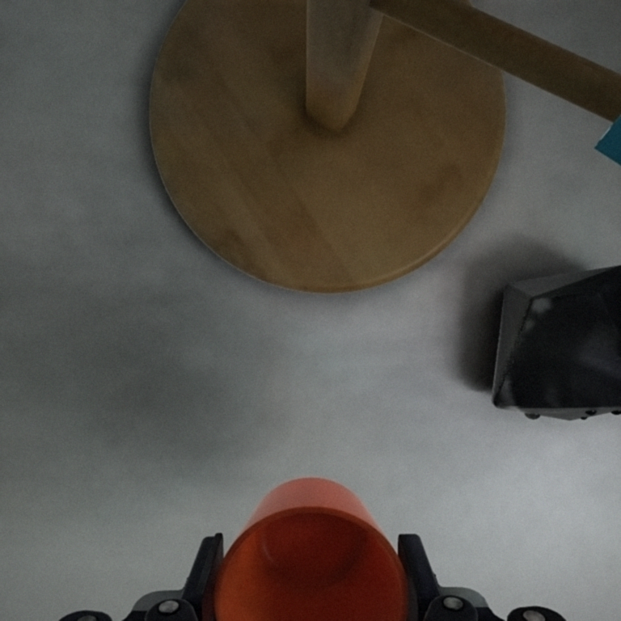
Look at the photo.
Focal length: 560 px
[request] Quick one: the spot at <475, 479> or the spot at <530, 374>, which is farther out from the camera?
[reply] Of the spot at <530, 374> and the spot at <475, 479>, the more remote from the camera is the spot at <475, 479>.
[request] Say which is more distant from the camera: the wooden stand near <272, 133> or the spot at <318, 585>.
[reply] Ranking the wooden stand near <272, 133> and the spot at <318, 585> by depth, the farther comes out as the wooden stand near <272, 133>.
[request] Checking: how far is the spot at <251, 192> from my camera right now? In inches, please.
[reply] The spot at <251, 192> lies at roughly 10.0 inches from the camera.
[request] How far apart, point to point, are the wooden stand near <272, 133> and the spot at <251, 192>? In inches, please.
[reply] distance from the wooden stand near <272, 133> to the spot at <251, 192> is roughly 1.1 inches
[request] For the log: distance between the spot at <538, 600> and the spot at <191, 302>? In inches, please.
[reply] The direct distance between the spot at <538, 600> and the spot at <191, 302> works out to 9.0 inches.
